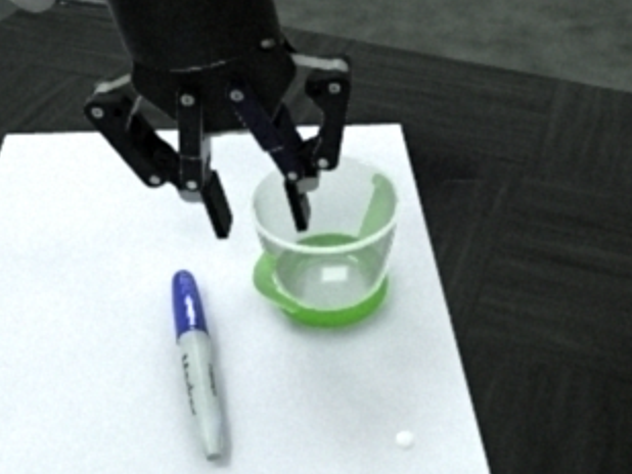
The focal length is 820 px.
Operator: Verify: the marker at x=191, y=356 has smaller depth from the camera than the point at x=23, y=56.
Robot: Yep.
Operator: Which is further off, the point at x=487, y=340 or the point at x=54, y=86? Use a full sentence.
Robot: Of the point at x=487, y=340 and the point at x=54, y=86, the one with the larger depth is the point at x=54, y=86.
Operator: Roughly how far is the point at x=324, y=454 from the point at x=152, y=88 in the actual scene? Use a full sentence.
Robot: The vector from the point at x=324, y=454 to the point at x=152, y=88 has a length of 0.21 m.
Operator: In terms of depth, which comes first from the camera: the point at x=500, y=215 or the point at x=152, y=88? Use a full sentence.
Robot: Depth-wise, of the point at x=500, y=215 and the point at x=152, y=88, the nearer is the point at x=152, y=88.
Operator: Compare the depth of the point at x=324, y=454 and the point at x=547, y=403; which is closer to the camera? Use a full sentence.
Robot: Between the point at x=324, y=454 and the point at x=547, y=403, the one more in the foreground is the point at x=324, y=454.
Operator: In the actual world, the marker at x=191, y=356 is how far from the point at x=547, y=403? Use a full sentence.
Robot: The Euclidean distance from the marker at x=191, y=356 to the point at x=547, y=403 measures 0.89 m.
